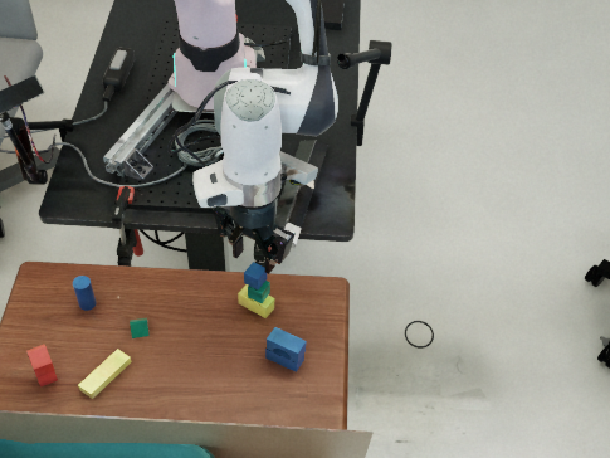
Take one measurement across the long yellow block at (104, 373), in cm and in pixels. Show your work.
True span ~ 9.2 cm
Edges: (84, 392), (125, 354)
Apparent span = sqrt((125 - 84)**2 + (392 - 354)**2) = 56 px
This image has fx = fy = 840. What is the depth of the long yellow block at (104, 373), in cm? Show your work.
Depth = focal length * true span / apparent span = 840 * 9.2 / 56 = 138.0 cm
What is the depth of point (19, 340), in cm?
143.0
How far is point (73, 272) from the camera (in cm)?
153.1
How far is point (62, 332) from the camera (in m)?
1.445
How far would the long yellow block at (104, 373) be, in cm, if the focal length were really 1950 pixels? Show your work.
Depth = focal length * true span / apparent span = 1950 * 9.2 / 56 = 320.4 cm
